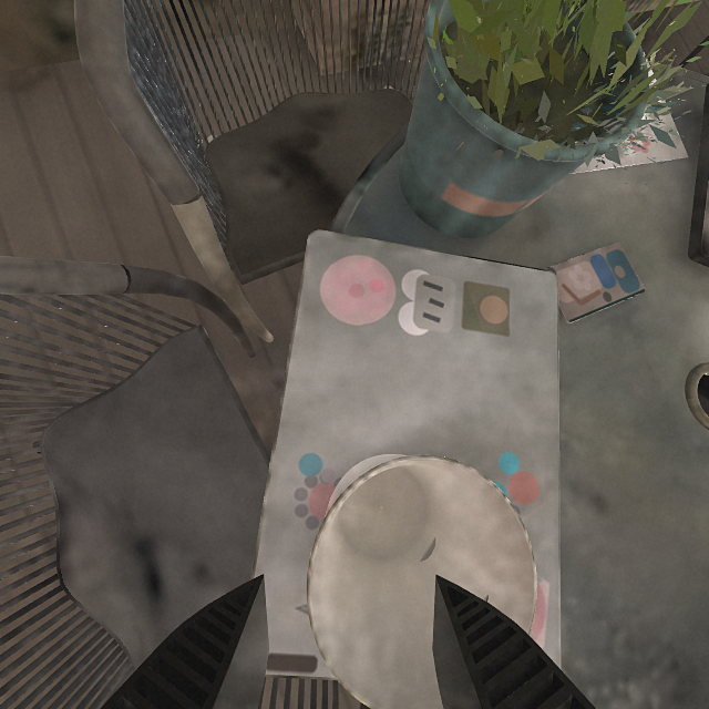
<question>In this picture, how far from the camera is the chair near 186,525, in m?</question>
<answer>about 0.472m</answer>
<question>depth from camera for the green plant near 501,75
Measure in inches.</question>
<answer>about 5.5in</answer>
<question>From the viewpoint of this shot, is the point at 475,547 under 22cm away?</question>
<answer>yes</answer>
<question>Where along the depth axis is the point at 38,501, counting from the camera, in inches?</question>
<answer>about 17.4in</answer>
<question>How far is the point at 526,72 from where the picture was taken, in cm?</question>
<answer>about 14.4cm</answer>
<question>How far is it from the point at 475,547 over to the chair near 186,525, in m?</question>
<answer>about 0.484m</answer>
